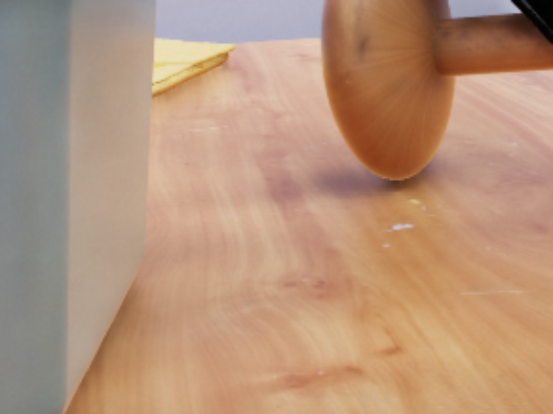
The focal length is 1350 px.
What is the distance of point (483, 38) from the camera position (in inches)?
23.78

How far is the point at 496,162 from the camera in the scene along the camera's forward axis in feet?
2.194

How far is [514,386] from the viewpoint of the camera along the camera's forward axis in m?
0.392

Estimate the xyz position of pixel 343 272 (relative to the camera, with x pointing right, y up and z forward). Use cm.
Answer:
(2.5, -2.5, 50.6)

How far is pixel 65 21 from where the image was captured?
0.337 m

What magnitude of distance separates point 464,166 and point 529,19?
101mm

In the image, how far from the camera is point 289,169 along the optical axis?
26.64 inches

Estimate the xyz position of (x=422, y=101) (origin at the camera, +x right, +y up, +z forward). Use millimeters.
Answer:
(66, 48, 610)

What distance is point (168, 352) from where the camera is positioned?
17.11 inches

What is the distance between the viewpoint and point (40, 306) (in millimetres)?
352

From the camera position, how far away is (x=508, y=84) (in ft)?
2.905

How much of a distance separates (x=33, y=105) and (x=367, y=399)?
0.130m

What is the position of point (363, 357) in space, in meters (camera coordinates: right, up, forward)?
(0.027, -0.047, 0.420)

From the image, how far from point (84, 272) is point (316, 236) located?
186mm

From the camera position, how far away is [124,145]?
43.8 cm
